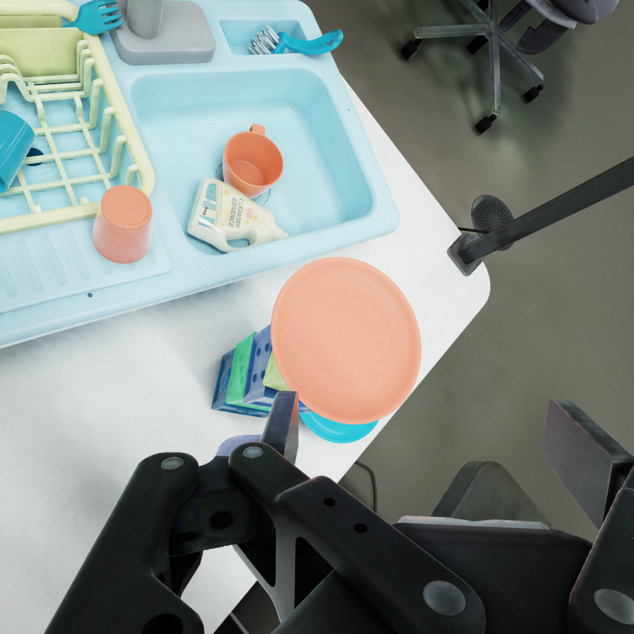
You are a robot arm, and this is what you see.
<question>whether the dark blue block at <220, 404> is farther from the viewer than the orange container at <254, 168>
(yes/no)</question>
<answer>no</answer>
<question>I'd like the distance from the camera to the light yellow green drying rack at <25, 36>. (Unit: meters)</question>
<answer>around 0.351 m</answer>
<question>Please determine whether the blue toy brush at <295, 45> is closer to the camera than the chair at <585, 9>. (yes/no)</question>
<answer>yes</answer>
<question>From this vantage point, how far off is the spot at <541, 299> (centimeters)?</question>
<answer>around 168.2 cm</answer>
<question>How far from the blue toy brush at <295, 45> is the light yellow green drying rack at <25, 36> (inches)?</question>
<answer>around 9.4 in</answer>
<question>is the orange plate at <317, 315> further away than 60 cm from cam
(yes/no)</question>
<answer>no</answer>
